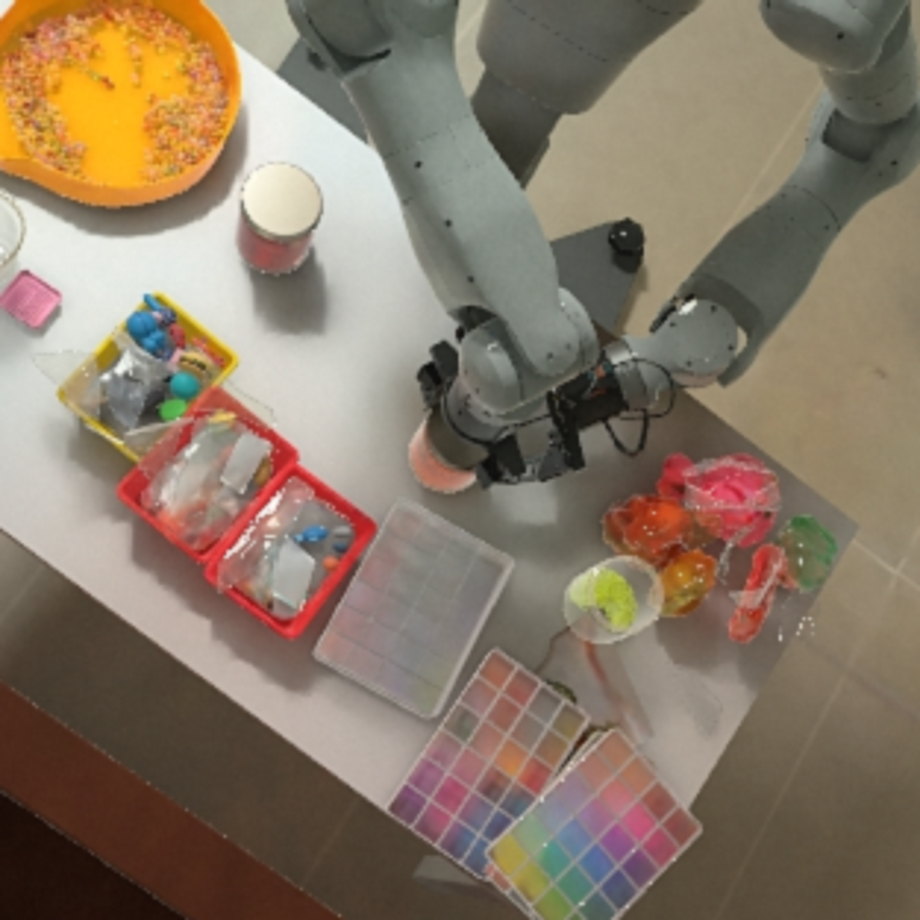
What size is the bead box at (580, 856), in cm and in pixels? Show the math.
Real span ≈ 19.5 cm
Edge pixels: (529, 908), (661, 776)
Span in the image = √((661 - 529)² + (908 - 776)²) = 187 px
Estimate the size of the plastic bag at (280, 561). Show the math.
Real span ≈ 12.0 cm
Edge pixels: (252, 596), (326, 504)
Span in the image = √((326 - 252)² + (596 - 504)²) = 118 px
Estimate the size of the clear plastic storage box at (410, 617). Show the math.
Real span ≈ 19.2 cm
Edge pixels: (371, 690), (459, 529)
Span in the image = √((459 - 371)² + (690 - 529)²) = 183 px
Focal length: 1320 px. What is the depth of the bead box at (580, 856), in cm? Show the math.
Depth = focal length × real span / span in the image = 1320 × 19.5 / 187 = 137.6 cm
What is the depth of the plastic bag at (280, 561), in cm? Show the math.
Depth = focal length × real span / span in the image = 1320 × 12.0 / 118 = 134.2 cm
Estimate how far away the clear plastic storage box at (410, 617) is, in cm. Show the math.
Depth = focal length × real span / span in the image = 1320 × 19.2 / 183 = 138.5 cm
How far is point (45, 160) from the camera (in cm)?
140.3
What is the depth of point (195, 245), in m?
1.436
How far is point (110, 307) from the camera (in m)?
1.398
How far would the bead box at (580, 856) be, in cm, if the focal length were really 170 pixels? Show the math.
Depth = focal length × real span / span in the image = 170 × 19.5 / 187 = 17.7 cm
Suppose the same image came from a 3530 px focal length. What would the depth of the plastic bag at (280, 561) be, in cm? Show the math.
Depth = focal length × real span / span in the image = 3530 × 12.0 / 118 = 359.0 cm
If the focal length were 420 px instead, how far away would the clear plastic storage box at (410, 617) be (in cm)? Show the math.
Depth = focal length × real span / span in the image = 420 × 19.2 / 183 = 44.1 cm
